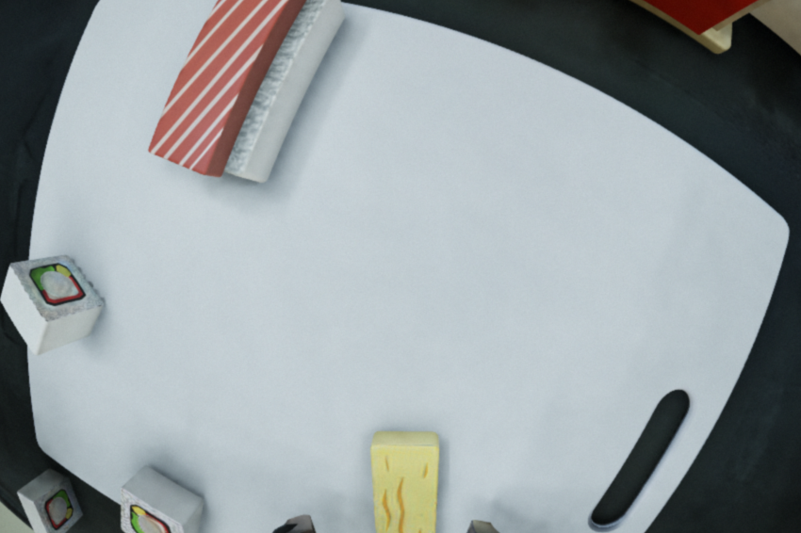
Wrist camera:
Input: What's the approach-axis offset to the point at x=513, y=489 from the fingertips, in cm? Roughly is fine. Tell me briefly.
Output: 3 centimetres more.
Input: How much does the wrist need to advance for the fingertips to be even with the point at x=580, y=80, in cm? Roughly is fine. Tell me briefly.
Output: Approximately 4 centimetres.
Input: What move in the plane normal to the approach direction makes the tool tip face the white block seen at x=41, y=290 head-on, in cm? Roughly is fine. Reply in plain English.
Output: Needs 14 centimetres left and 9 centimetres up to point at the white block seen at x=41, y=290.
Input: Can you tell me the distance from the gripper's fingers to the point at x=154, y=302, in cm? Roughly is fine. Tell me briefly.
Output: About 13 centimetres straight-line.
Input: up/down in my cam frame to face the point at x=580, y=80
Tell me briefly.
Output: Direction: up.
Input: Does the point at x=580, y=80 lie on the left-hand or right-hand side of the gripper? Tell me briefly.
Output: Should be right.
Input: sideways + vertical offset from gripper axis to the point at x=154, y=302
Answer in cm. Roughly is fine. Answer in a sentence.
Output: In the end effector's frame, pointing the fingers straight at the point at x=154, y=302 calls for a shift of 10 centimetres left and 7 centimetres up.
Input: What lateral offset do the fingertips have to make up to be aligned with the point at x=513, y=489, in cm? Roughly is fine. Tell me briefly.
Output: Close to 5 centimetres right.
